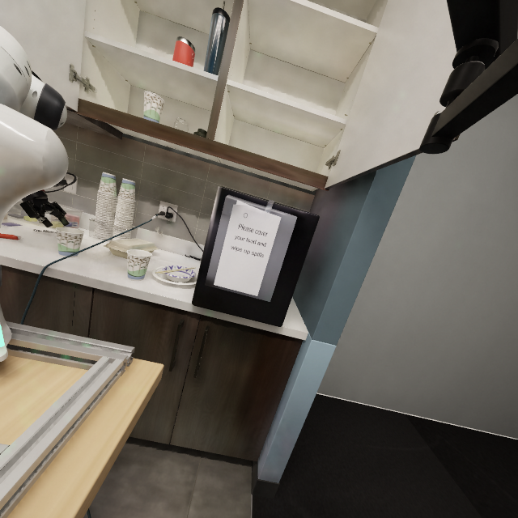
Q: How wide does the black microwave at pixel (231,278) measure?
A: Somewhere near 35.6 centimetres.
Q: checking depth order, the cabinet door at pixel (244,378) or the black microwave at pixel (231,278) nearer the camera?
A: Should be the black microwave.
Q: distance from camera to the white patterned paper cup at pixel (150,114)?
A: Roughly 88.9 centimetres from the viewpoint.
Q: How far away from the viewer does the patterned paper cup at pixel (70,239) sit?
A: I'd estimate 80.0 centimetres.
